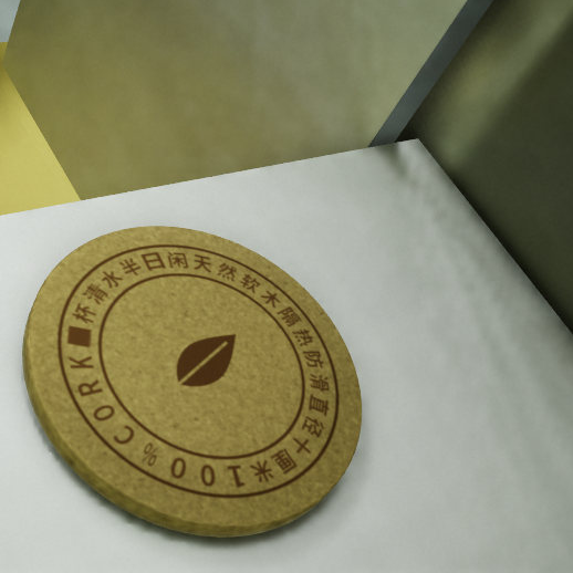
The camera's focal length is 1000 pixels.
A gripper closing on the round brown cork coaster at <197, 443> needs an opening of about 9.8 centimeters.
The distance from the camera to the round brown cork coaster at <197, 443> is 26.1 centimeters.
